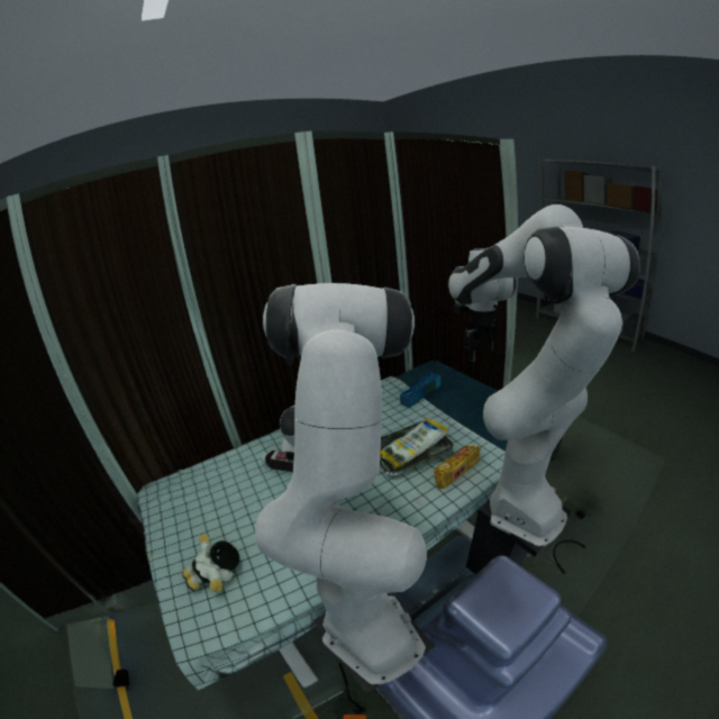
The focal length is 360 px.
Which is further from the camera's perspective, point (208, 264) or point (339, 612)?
point (208, 264)

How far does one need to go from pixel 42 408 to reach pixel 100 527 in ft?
1.670

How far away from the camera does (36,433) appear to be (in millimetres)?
757

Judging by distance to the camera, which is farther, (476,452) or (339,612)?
(476,452)

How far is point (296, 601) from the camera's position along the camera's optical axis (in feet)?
2.238

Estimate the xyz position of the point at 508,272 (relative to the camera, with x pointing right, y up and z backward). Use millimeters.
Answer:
(308, 180, -678)

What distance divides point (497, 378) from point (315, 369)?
1.808 meters

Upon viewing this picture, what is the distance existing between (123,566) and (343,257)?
1.533 m

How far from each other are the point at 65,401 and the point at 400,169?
1.468 metres

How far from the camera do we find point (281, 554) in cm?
43.2

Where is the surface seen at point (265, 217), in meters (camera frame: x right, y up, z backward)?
(-0.312, 0.473, -1.092)

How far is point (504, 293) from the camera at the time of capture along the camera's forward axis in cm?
84.7

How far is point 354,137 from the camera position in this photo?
1.151 metres

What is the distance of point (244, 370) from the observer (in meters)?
1.273

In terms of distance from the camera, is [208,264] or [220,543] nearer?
[220,543]

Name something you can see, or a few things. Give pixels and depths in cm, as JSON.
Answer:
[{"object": "plush toy", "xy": [207, 563], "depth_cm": 71.5}, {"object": "tray", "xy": [428, 455], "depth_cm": 108.3}, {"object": "gold biscuit package", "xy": [444, 480], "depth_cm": 94.5}, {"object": "blue cookie box", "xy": [406, 400], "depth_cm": 131.4}]

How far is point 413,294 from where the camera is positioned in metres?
1.593

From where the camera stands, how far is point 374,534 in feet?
1.362
